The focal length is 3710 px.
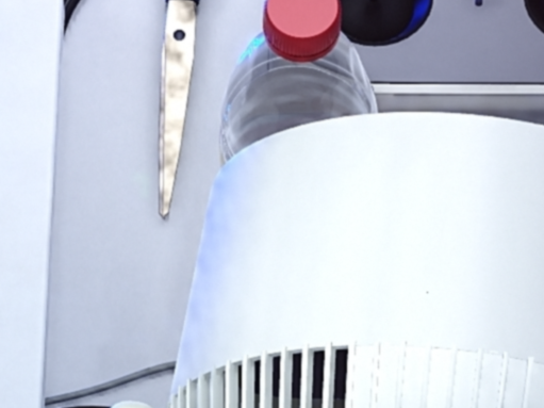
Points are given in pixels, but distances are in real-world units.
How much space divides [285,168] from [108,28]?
356 mm

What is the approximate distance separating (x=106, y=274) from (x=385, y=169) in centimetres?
33.3

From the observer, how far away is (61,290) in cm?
163.2

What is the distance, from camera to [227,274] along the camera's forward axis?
1.351m

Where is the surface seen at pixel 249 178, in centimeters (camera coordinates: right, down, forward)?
(-0.8, -0.9, 136.5)

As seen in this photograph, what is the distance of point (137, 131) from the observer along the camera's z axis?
65.62 inches

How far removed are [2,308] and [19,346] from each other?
19 millimetres

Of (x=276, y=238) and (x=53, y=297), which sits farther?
(x=53, y=297)

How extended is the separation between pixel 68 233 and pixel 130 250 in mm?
29

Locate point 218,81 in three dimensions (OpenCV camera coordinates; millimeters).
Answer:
(-24, -55, 1678)

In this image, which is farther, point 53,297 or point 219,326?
point 53,297

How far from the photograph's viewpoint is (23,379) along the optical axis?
1.550 metres

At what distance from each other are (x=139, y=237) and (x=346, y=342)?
0.359 meters

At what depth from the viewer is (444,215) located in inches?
51.67

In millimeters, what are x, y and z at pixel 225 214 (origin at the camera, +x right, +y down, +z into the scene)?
(-17, 4, 1372)

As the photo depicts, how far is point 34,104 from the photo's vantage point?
1.606m

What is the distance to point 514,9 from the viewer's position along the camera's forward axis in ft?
5.374

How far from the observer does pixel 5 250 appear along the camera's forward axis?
1576 millimetres

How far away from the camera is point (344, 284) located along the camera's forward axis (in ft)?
4.293

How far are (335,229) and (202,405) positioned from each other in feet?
0.264
